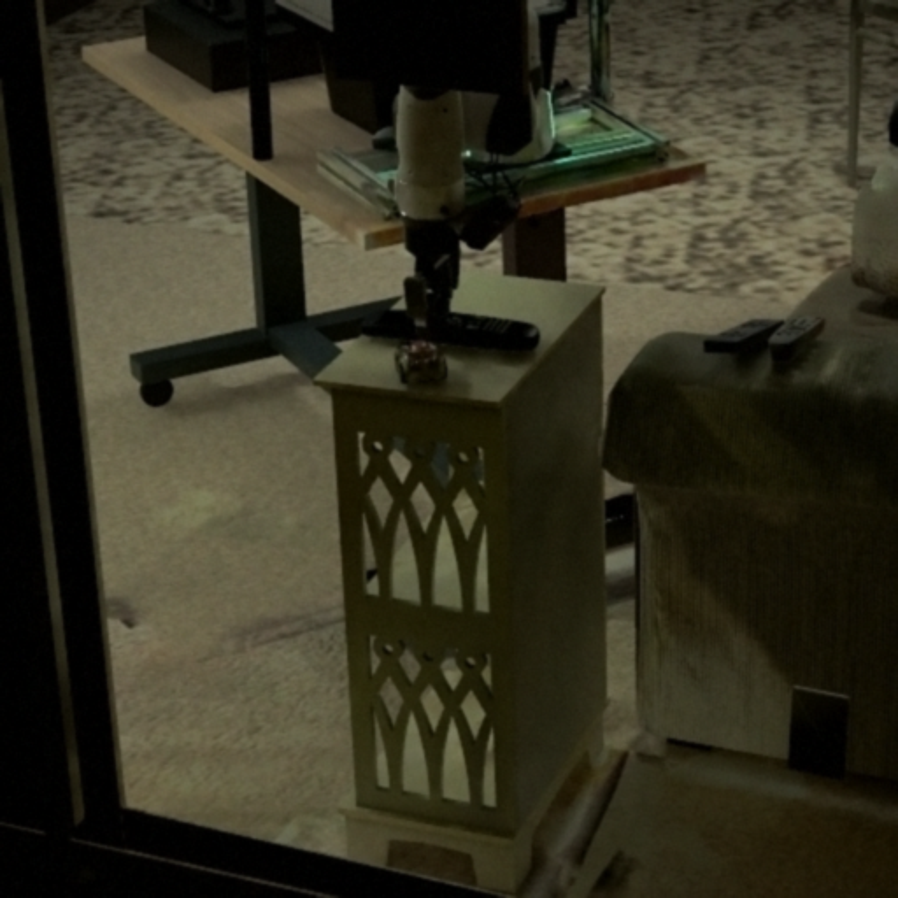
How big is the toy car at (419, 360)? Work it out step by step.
Actual size: about 6.5 cm
Opposite edges: (394, 365), (443, 357)
Size in the image = sqrt((443 - 394)^2 + (365 - 357)^2) = 50 px
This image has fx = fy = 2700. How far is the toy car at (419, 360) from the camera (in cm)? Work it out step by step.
Depth = focal length * actual size / size in the image = 2700 * 6.5 / 50 = 351.0 cm
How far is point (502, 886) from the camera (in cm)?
373.4
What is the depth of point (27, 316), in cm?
353.9
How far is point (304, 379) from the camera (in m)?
5.396
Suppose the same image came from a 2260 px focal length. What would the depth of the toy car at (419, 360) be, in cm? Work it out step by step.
Depth = focal length * actual size / size in the image = 2260 * 6.5 / 50 = 293.8 cm
